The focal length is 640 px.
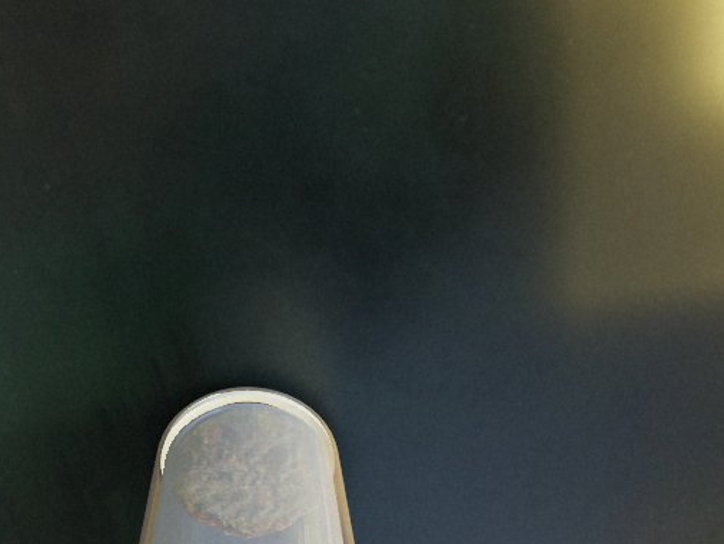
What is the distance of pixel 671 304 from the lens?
152mm

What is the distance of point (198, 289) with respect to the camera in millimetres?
132

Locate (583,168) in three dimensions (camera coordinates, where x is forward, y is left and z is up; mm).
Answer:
(135, -49, 23)

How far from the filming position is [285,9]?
114 mm

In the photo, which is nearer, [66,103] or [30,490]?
[66,103]

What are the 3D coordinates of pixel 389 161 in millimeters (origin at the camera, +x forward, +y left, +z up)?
(128, -6, 22)

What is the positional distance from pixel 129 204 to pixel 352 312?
5.3cm

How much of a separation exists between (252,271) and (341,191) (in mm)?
25

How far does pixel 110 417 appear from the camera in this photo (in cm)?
14.0

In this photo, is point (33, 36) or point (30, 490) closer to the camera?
point (33, 36)

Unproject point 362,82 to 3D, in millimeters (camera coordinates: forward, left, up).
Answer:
(122, -1, 37)

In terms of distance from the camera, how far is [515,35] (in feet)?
0.402

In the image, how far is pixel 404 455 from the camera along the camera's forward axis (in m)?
0.156

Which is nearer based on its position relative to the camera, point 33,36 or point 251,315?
point 33,36

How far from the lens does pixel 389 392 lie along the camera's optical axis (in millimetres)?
148

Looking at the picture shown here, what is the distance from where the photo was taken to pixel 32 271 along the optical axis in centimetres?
12.4

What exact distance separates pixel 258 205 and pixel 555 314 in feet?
0.242

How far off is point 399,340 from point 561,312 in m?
0.040

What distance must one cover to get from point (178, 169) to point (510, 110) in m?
0.068

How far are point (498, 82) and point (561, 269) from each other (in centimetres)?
4.5

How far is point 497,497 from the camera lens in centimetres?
16.7
